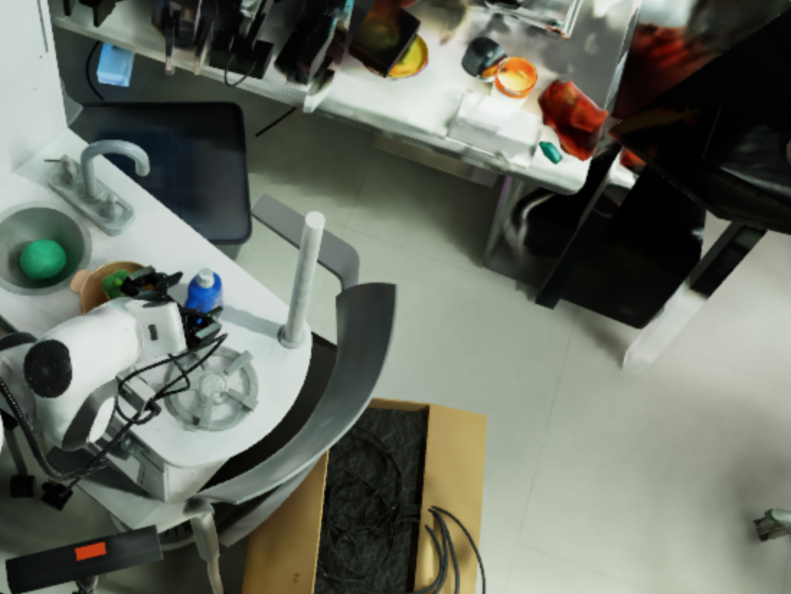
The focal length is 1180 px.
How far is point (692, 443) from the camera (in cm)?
279.1
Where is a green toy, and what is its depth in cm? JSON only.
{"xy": [39, 264], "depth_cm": 181.8}
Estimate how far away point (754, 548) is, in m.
2.696
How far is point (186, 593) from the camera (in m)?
2.483
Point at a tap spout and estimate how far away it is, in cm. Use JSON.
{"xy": [97, 149], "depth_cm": 172.9}
